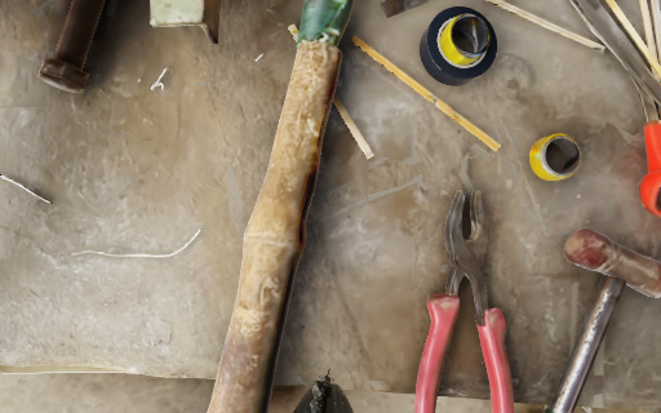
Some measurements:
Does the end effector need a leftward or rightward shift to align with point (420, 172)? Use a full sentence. From the hand's current position, point (420, 172) is to the right.
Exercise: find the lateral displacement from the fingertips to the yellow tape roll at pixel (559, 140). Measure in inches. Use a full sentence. To be in line with the yellow tape roll at pixel (559, 140), the fingertips should slide 7.3 inches to the right.
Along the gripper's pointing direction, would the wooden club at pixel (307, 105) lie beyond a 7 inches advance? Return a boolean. True
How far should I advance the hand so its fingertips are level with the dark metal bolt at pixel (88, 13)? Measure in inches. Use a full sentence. Moving straight along its axis, the tool tip reaches the level of the dark metal bolt at pixel (88, 13) after 9.6 inches.
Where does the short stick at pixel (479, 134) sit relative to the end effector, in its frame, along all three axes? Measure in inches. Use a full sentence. To touch the short stick at pixel (479, 134), the robot must shift its gripper 4.7 inches to the right, 0.4 inches up and 10.6 inches forward.
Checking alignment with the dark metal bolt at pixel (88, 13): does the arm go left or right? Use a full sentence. Measured against the claw, the dark metal bolt at pixel (88, 13) lies left.
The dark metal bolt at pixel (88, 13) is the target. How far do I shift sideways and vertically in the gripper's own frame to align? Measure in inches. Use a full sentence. To center the dark metal bolt at pixel (88, 13) on the tool axis, the gripper moves 6.3 inches to the left and 3.8 inches up.
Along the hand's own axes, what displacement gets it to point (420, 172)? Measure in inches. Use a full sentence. Measured from the fingertips in the gripper's frame, point (420, 172) lies 2.8 inches to the right, 0.6 inches down and 9.9 inches forward.
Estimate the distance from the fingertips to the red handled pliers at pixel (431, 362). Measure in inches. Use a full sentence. Measured at the fingertips, my distance to the red handled pliers at pixel (431, 362) is 9.6 inches.
